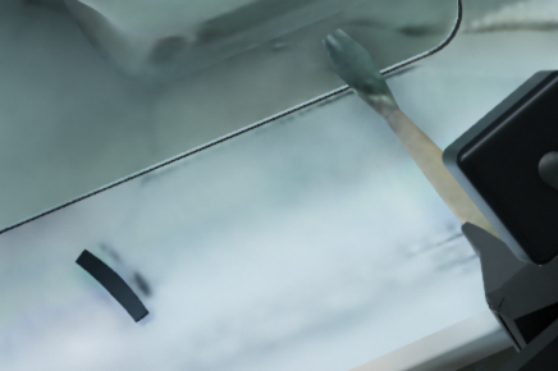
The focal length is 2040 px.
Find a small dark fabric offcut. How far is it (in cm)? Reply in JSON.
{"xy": [126, 293], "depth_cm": 74.2}
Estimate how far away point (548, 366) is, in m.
0.62
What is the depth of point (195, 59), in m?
0.76
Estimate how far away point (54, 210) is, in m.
0.76
